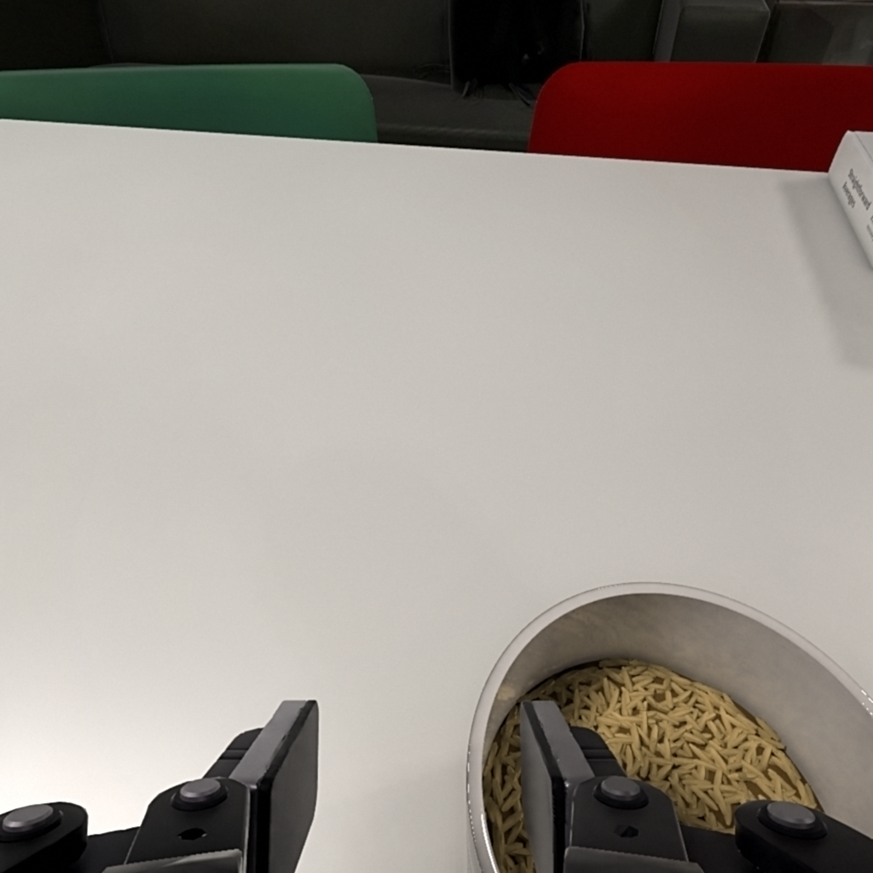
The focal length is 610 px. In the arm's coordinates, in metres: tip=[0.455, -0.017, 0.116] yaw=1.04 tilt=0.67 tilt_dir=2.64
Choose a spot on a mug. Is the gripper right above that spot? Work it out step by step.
Mug: at (835, 708)
Spot straight below the gripper: (433, 848)
Offset right in the image: about 0.092 m
Offset up in the image: about 0.010 m
Image right, in the arm's axes = (cos(yaw), sin(yaw)) = (cos(1.04), sin(1.04)) = (0.506, 0.862)
Image up, in the arm's axes = (-sin(yaw), cos(yaw)) = (-0.862, 0.506)
Move = offset right * image right + offset up * image up = 0.092 * (0.506, 0.862) + 0.010 * (-0.862, 0.506) = (0.038, 0.084) m
Goal = tip + move = (0.455, -0.017) + (0.038, 0.084) = (0.493, 0.067) m
Distance to move = sqrt(0.038^2 + 0.084^2) = 0.092 m
Lined up (within 0.02 m)? 0.092 >= 0.02, so no
